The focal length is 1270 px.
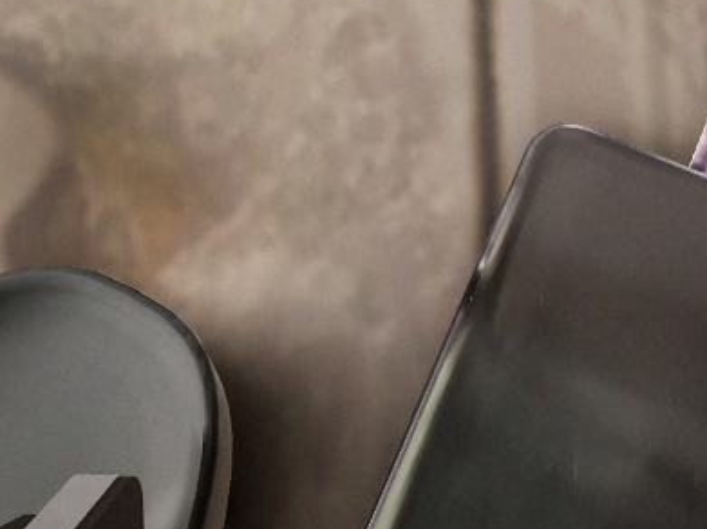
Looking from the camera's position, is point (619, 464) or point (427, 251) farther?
point (427, 251)

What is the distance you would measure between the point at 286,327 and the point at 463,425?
0.039 m

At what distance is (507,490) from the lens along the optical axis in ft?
0.718

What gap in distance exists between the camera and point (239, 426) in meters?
0.232

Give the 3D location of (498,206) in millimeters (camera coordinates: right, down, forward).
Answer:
(28, -11, 245)

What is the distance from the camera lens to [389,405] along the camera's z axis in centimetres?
23.3

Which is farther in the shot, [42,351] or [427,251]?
[427,251]

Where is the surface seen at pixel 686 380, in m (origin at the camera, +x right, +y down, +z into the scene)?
(0.060, 0.021, 0.225)

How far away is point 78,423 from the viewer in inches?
8.22

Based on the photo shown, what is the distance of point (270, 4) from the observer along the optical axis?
260 millimetres

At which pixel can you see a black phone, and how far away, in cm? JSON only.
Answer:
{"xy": [550, 412], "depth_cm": 22.3}

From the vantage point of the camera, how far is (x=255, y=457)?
231 millimetres

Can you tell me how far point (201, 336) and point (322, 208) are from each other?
3.4 centimetres

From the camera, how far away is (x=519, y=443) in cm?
22.1

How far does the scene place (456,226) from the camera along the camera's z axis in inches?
9.61

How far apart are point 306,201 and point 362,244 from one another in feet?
0.046

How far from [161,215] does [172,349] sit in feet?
0.146
